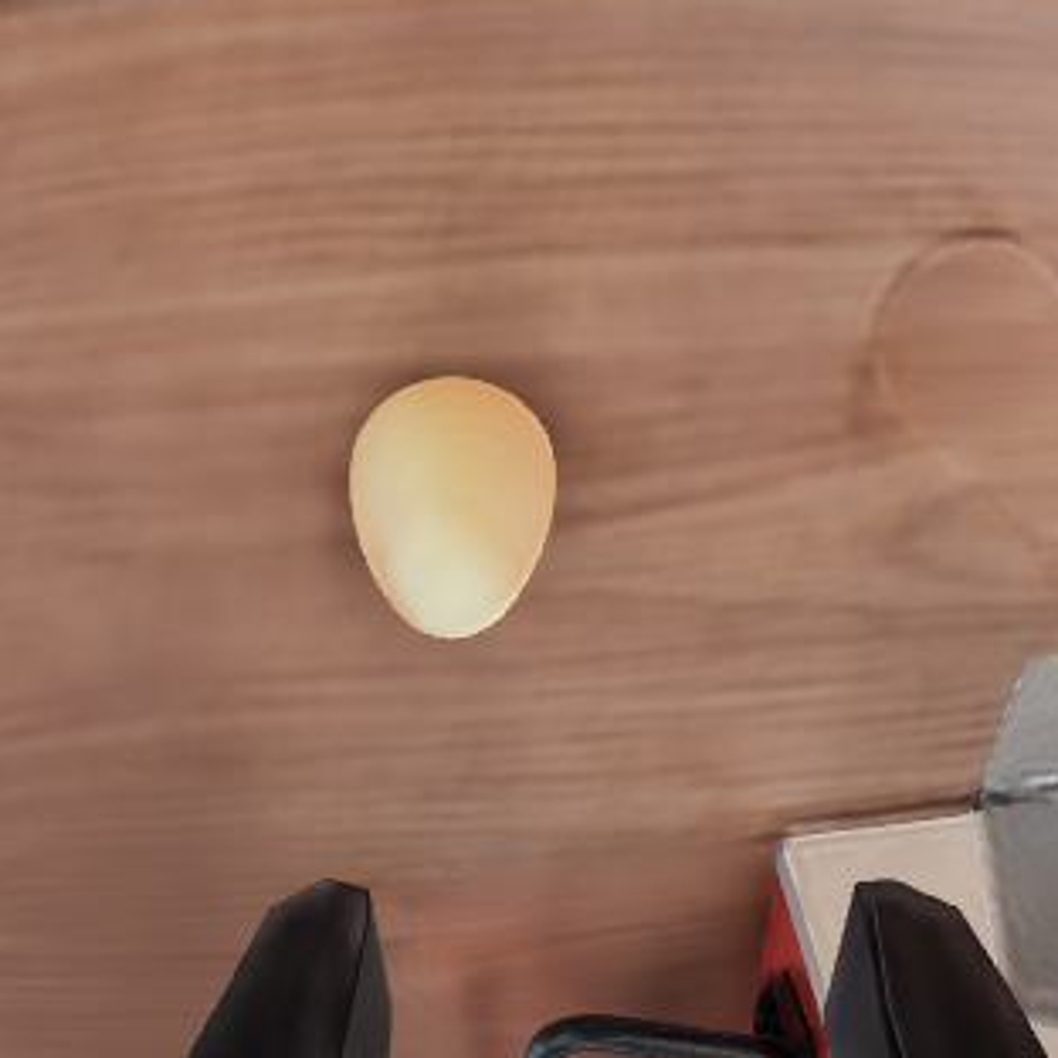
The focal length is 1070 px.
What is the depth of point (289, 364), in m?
0.17
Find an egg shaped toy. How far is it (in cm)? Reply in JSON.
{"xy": [422, 527], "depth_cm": 14.5}
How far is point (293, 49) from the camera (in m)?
0.15
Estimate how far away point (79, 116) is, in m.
0.15
